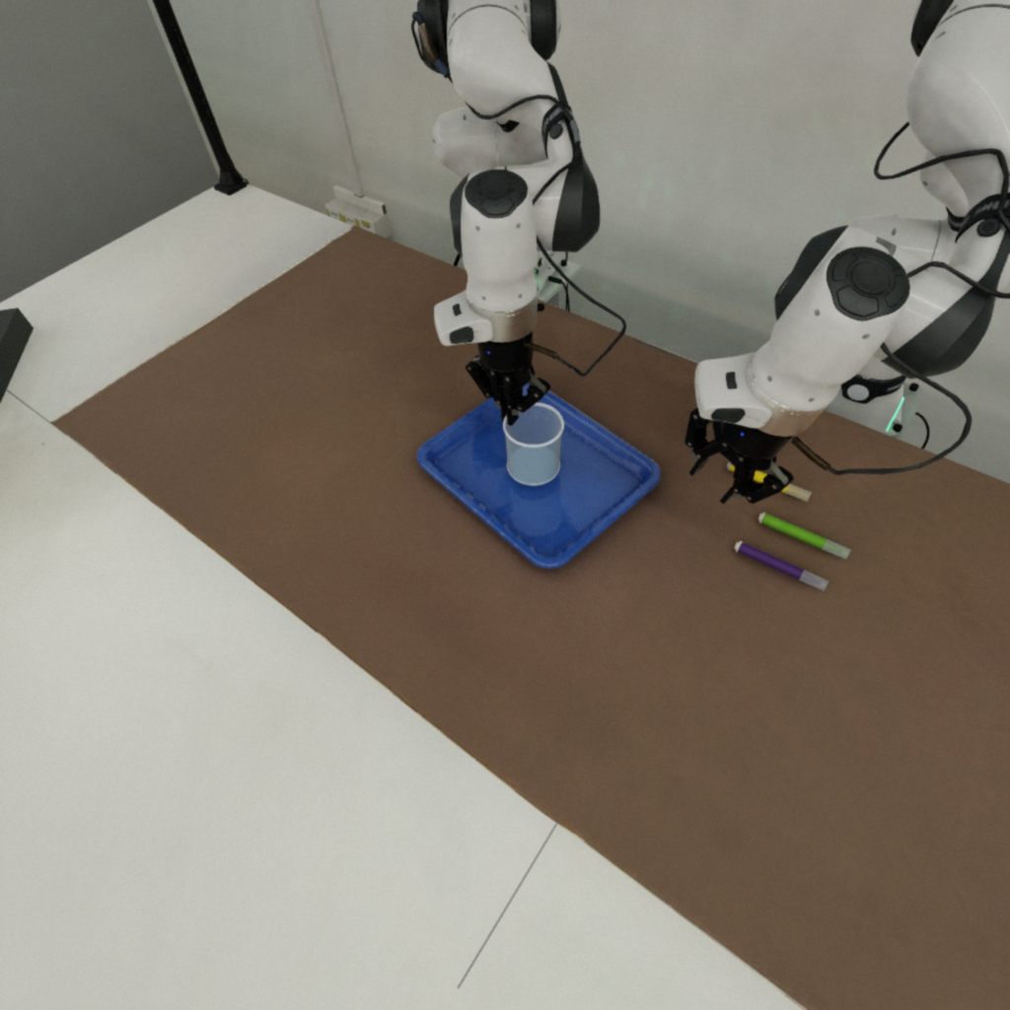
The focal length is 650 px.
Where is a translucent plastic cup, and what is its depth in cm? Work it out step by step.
Pixel: (535, 448)
Edges: (506, 447), (561, 441)
Apparent size = √((561 − 506)² + (447 − 441)²) = 55 px
Physical size ≈ 8.3 cm
Distance = focal length × physical size ÷ apparent size = 650 × 8.3 ÷ 55 = 98.1 cm
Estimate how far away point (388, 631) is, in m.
0.901
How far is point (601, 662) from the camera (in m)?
0.855
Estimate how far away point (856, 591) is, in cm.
89.6
